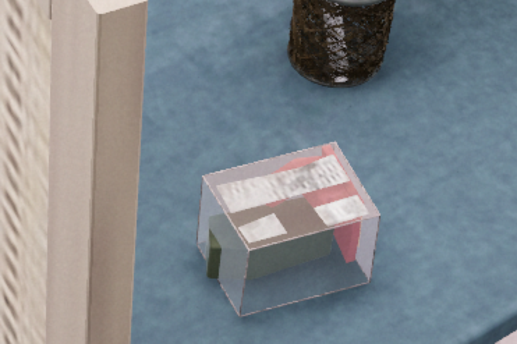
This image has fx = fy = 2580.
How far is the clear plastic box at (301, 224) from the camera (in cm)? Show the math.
Real span: about 14.5 cm
Endpoints: (200, 251), (374, 205)
Span in pixels = sqrt((374 - 200)^2 + (251 - 205)^2) = 180 px
Distance = focal length * real span / span in pixels = 2580 * 14.5 / 180 = 207.8 cm
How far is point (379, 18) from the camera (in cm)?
211.5
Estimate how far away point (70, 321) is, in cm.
86.7
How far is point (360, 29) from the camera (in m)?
2.204
